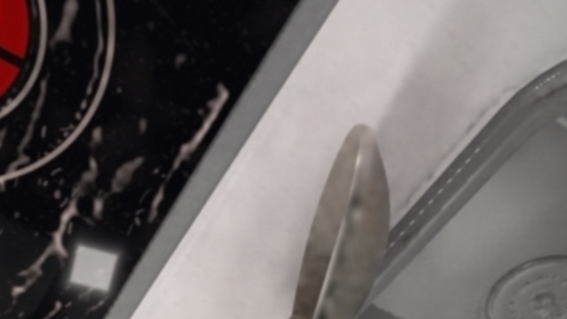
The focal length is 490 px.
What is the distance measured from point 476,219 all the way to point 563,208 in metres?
0.035

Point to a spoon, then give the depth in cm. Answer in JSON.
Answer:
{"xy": [352, 270], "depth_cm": 7.8}

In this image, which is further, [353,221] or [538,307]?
[538,307]

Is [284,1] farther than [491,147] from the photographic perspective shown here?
No

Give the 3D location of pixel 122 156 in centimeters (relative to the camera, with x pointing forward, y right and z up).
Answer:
(12.6, -4.2, 0.1)

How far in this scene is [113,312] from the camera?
15.3cm

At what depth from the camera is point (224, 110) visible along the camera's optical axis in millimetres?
123

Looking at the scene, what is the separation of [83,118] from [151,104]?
18 mm

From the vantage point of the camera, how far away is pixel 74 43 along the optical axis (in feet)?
0.369

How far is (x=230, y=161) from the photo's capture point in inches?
5.19

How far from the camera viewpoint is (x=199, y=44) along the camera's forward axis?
0.115m

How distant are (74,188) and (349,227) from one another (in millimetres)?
88

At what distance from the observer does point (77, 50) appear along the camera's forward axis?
113 mm

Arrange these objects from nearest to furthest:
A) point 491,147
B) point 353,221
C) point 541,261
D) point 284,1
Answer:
point 353,221, point 284,1, point 491,147, point 541,261

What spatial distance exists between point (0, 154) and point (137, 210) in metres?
0.038

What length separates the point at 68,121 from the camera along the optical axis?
12.1 centimetres

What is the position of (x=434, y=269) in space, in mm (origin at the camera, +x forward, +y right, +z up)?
(224, 67, -49)

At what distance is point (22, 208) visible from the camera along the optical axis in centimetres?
13.1
